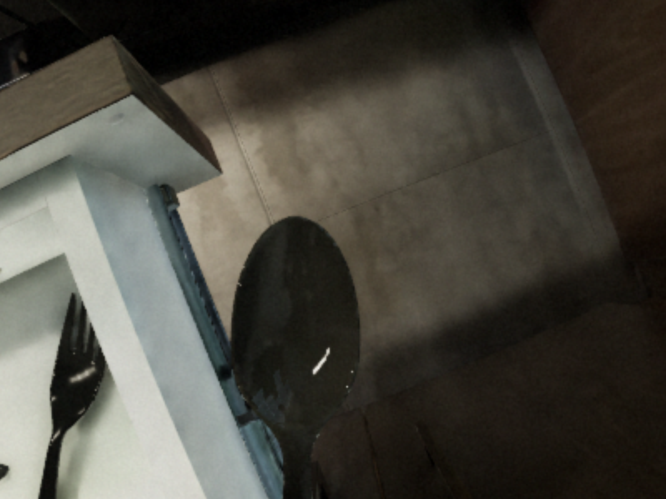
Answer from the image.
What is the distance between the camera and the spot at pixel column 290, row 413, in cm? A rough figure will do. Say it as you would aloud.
Fifteen centimetres.
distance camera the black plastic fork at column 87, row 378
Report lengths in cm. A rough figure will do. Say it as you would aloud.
Twenty-six centimetres.
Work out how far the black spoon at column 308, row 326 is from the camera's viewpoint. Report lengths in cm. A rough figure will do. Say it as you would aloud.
Sixteen centimetres.
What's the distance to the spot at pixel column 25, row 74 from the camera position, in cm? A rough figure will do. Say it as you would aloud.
Eighty-four centimetres.
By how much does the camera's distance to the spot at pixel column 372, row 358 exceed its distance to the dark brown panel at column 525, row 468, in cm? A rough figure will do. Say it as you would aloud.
Fifty-one centimetres.
